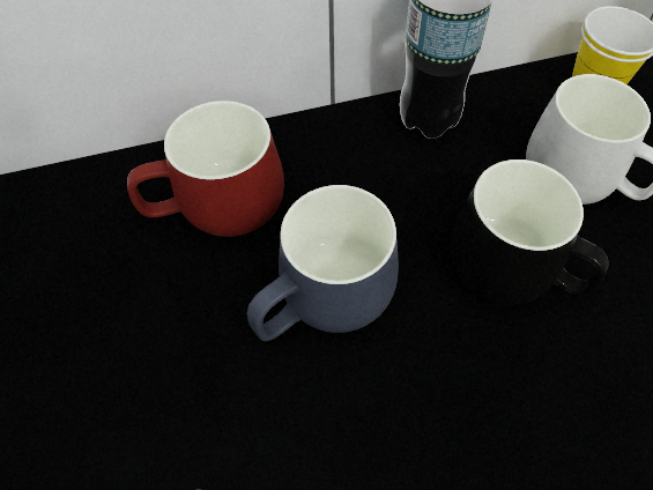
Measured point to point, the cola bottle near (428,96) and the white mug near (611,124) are 0.18 m apart.
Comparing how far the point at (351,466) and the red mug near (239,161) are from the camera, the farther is the red mug near (239,161).
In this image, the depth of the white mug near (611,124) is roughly 0.50 m.
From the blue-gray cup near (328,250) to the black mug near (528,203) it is 0.18 m.
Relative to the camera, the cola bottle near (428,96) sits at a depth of 0.50 m.
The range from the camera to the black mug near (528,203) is 0.46 m.
